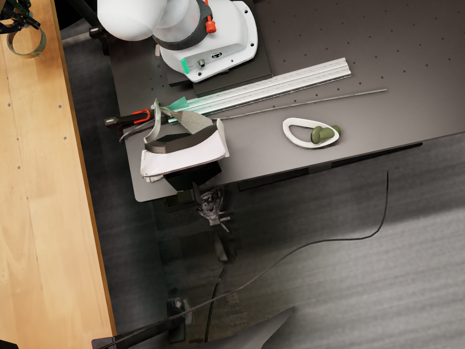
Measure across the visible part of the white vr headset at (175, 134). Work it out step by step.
Actual size ~ 17.7 cm
Edge pixels: (143, 139), (223, 128)
Size in pixels = sqrt((223 - 143)**2 + (139 - 128)**2) = 81 px
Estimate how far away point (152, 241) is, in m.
2.11
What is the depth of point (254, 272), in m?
2.03
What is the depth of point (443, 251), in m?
1.95
